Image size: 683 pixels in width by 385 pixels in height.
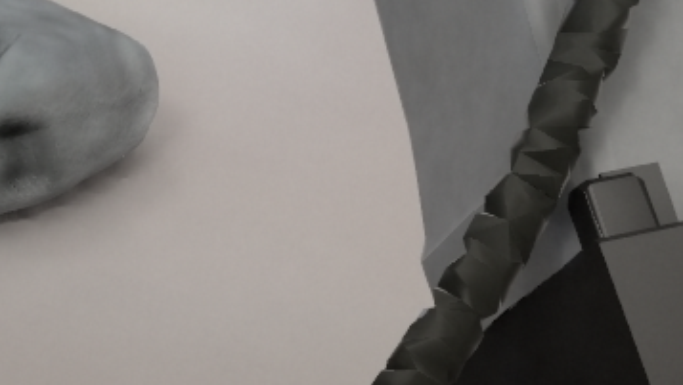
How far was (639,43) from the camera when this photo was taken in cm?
90.4

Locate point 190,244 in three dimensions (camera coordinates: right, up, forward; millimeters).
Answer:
(-32, -11, 1240)

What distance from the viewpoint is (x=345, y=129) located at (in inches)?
50.98

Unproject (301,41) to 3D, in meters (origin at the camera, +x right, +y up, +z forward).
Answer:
(-0.009, 0.034, 1.334)

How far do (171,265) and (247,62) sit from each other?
4.05 inches

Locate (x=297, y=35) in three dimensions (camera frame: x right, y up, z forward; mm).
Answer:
(-10, 35, 1337)

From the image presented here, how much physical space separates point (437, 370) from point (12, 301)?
0.344m

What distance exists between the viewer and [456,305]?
87.6cm

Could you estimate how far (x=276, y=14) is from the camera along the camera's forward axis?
1.346m

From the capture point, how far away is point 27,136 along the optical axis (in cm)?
124.0

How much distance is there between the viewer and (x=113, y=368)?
1188 mm

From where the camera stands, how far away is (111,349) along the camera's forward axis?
1195 mm

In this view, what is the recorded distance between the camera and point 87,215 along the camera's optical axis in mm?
1248

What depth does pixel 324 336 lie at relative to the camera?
47.53 inches
